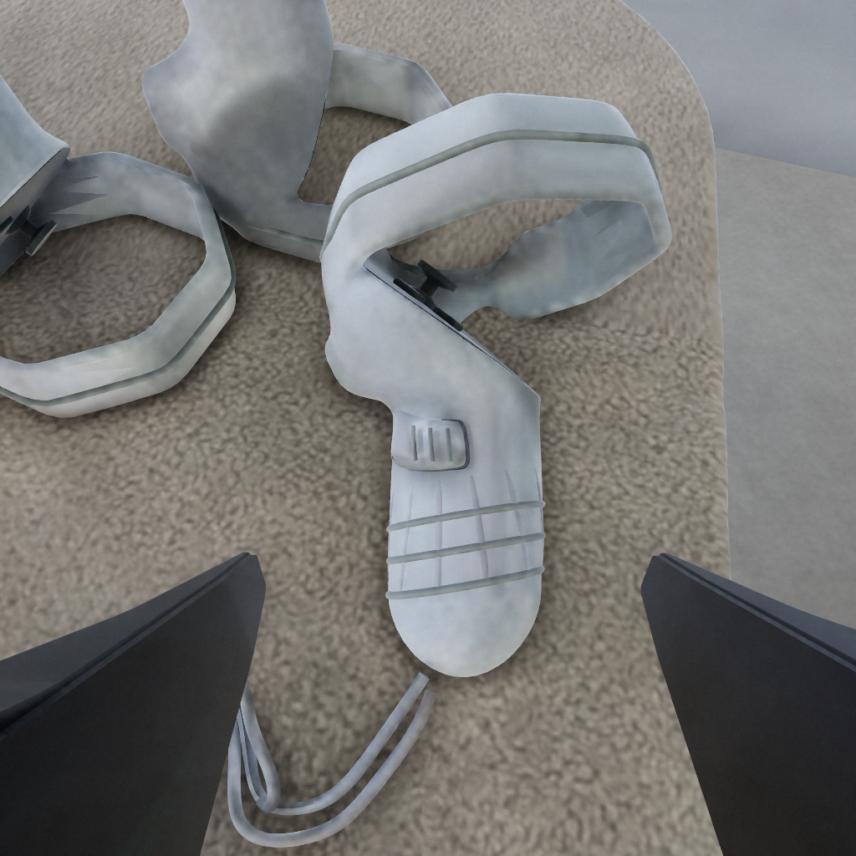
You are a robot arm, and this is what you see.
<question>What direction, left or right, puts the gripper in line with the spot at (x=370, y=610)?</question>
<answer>left</answer>
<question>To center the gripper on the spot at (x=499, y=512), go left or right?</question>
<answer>right</answer>
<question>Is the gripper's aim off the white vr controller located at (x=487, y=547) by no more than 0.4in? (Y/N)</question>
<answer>N</answer>
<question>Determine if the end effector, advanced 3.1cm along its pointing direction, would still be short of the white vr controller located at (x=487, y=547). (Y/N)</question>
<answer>N</answer>
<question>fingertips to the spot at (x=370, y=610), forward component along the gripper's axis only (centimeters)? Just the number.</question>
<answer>2.5</answer>
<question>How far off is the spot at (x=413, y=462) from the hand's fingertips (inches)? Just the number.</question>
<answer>1.8</answer>
